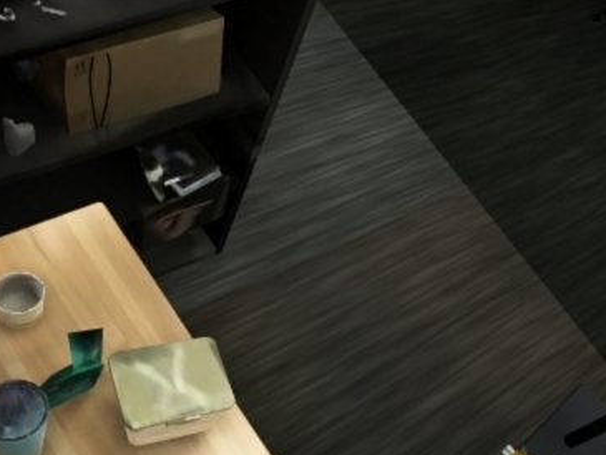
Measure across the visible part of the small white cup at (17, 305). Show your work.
True size ≈ 9.0 cm
Endpoints: (17, 272), (17, 328)
Size in the image = 328 − 272 = 56 px
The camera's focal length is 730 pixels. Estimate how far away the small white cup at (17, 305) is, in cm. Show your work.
Depth = focal length × true size ÷ size in the image = 730 × 9.0 ÷ 56 = 117.3 cm
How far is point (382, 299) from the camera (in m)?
2.74
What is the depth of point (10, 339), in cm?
116.3
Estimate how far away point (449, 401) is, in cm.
262.4
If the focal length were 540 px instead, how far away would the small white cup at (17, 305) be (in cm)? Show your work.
Depth = focal length × true size ÷ size in the image = 540 × 9.0 ÷ 56 = 86.8 cm
